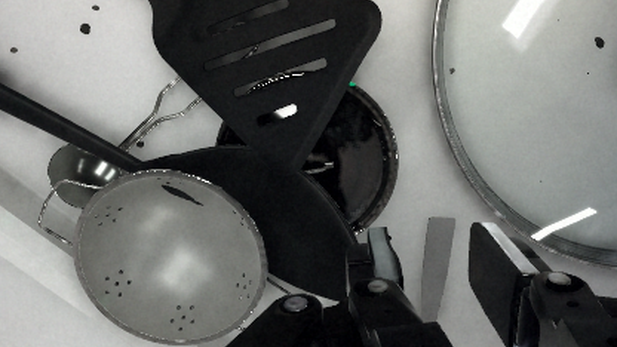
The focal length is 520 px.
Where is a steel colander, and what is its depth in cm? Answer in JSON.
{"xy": [149, 224], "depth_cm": 28.8}
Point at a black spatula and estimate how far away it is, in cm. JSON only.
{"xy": [322, 95], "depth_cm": 22.4}
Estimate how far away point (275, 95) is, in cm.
23.5
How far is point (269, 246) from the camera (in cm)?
29.1
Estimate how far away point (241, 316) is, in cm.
27.0
